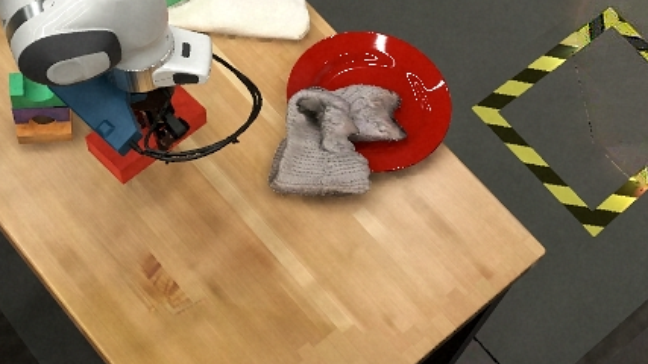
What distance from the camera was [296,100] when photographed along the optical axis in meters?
1.531

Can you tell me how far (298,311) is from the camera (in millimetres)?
1452

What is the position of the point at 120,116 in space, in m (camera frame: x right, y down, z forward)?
(-0.241, -0.079, 1.257)

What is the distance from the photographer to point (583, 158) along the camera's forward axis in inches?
111.16

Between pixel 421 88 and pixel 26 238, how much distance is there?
2.061 feet

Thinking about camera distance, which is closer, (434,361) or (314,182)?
(314,182)

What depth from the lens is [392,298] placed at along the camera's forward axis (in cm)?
147.8

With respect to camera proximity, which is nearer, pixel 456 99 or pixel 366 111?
pixel 366 111

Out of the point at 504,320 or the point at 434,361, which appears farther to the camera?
the point at 504,320

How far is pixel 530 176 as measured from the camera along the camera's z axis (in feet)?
9.100

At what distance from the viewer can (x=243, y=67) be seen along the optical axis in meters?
1.628

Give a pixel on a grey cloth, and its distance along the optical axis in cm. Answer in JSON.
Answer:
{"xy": [298, 164], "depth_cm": 152.6}

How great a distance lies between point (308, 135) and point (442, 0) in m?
1.584

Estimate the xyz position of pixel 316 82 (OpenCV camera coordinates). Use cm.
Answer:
(-1.1, -15.5, 162.0)

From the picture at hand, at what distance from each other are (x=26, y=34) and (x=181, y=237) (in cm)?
42.7

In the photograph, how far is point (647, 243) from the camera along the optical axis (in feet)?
8.940

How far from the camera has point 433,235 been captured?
60.30 inches

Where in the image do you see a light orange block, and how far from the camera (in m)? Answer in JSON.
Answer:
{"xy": [23, 131], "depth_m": 1.506}

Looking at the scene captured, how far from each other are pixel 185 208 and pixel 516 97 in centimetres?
159.3
